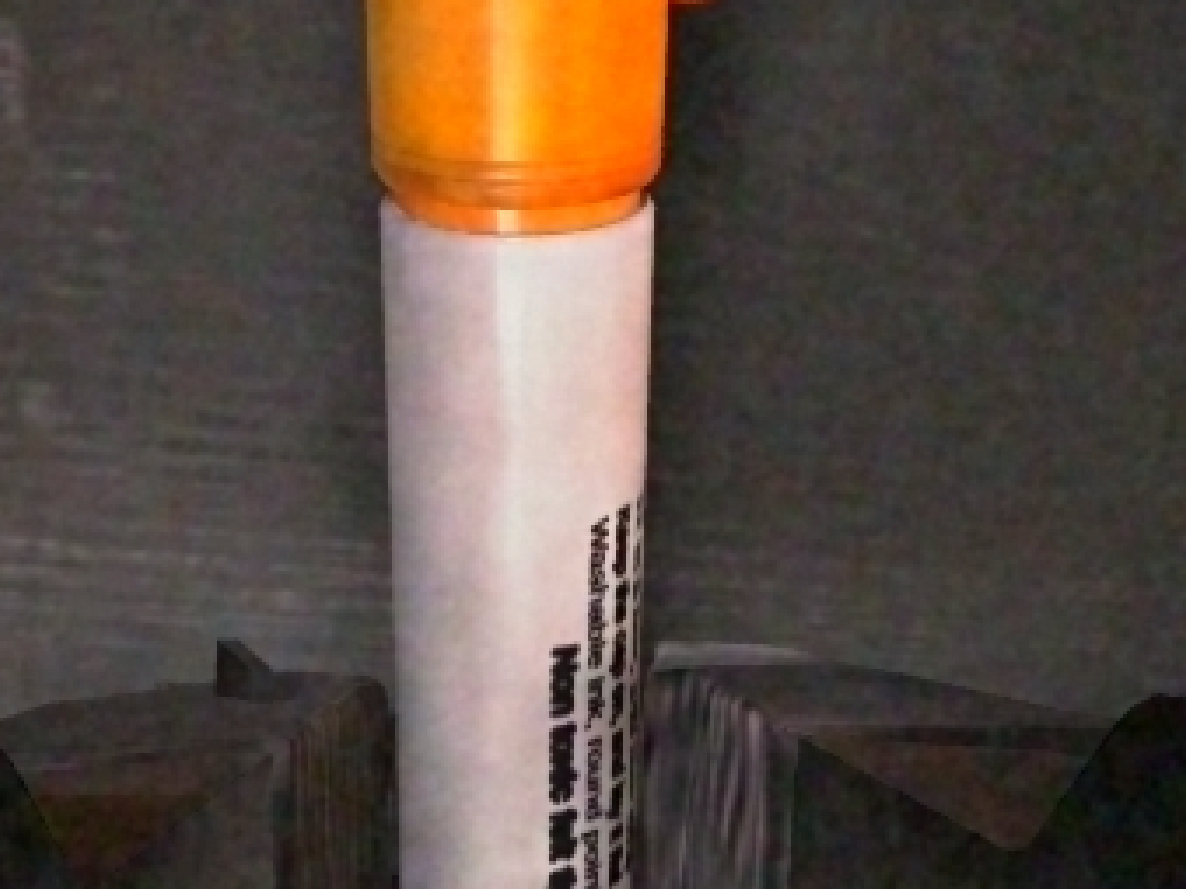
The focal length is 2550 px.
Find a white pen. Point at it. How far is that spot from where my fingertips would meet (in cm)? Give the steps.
Where the fingertips would meet: at (510, 782), depth ≈ 13.1 cm
White pen: at (565, 341), depth ≈ 11.2 cm
Forward = object depth - fingertip depth = 11.2 - 13.1 = -1.9 cm
Right of the fingertips ≈ 0.2 cm
Down from the fingertips ≈ -2.4 cm
Distance = √(forward² + right² + down²) = √((-1.9)² + 0.2² + (-2.4)²) = 3.1 cm
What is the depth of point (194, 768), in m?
0.097
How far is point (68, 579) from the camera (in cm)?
15.0
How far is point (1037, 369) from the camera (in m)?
0.152
